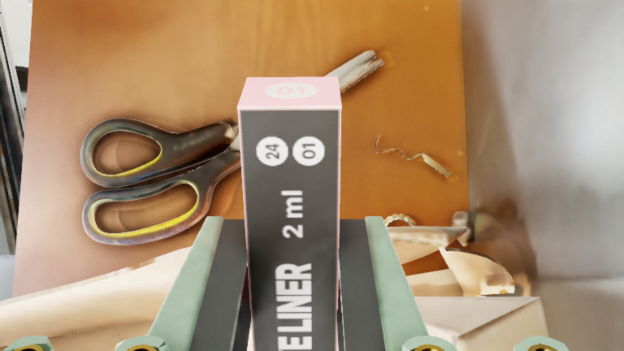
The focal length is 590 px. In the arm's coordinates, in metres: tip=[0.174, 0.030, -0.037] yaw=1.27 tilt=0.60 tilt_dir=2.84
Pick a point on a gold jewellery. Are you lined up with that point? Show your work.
Gold jewellery: at (442, 169)
Where the gripper would land if lowered straight down: (295, 256)
Error right in the image ~ 0.086 m
Error up in the image ~ 0.055 m
Image right, in the arm's axes = (cos(yaw), sin(yaw)) = (cos(1.27), sin(1.27)) = (0.296, 0.955)
Image up, in the arm's axes = (-sin(yaw), cos(yaw)) = (-0.955, 0.296)
Move = error right * image right + error up * image up = 0.086 * (0.296, 0.955) + 0.055 * (-0.955, 0.296) = (-0.027, 0.098) m
Target = tip + move = (0.174, 0.030) + (-0.027, 0.098) = (0.147, 0.128) m
Distance to move = sqrt((-0.027)**2 + 0.098**2) = 0.102 m
Lined up (within 0.02 m)? 0.102 >= 0.02, so no
